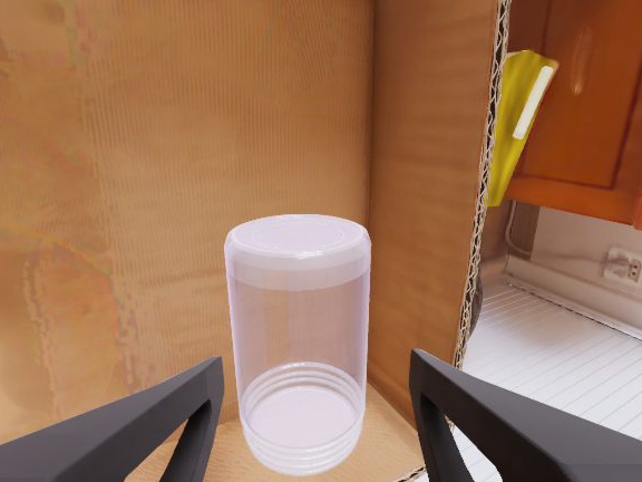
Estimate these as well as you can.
(1) What's the depth of the clear plastic jar @ <309, 257> in this frame? Answer in millimetres. Number only.
Solution: 116
(2) Find out if point <404, 233> is farther than 300 mm from the camera
Solution: no
(3) Find the distance between point <192, 470> and the camera. Answer in millimetres. Number only.
Solution: 102
